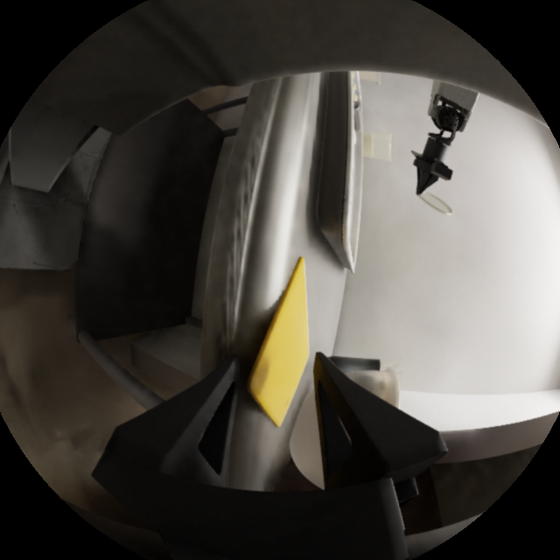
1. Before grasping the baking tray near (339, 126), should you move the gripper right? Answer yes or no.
Yes.
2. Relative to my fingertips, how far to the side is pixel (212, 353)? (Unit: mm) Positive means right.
-39
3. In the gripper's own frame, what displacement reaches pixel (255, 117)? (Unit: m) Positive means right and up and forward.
[-0.014, 0.139, 0.061]
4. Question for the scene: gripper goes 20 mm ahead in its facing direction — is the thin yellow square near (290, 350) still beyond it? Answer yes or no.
Yes.
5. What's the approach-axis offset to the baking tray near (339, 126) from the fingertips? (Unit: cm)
10.3
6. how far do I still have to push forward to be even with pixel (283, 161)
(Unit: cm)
4.5
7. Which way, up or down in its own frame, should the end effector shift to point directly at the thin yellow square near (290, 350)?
down
